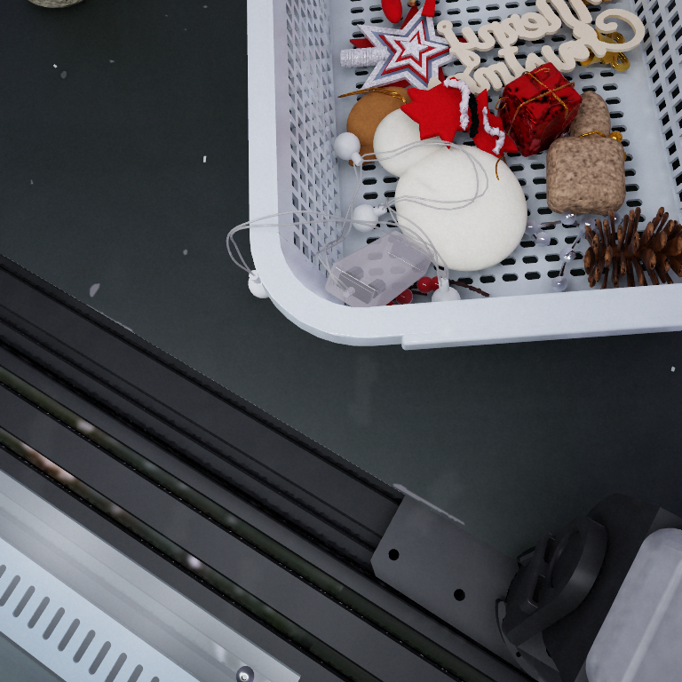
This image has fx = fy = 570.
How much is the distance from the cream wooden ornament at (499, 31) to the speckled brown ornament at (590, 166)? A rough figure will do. 11 centimeters.
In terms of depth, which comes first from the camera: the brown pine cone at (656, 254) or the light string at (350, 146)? The brown pine cone.
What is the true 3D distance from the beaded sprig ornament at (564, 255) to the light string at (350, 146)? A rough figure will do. 15 centimeters.
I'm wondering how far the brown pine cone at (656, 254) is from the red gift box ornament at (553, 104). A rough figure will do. 11 centimeters.
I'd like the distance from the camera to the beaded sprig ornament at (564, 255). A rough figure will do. 33 centimeters.
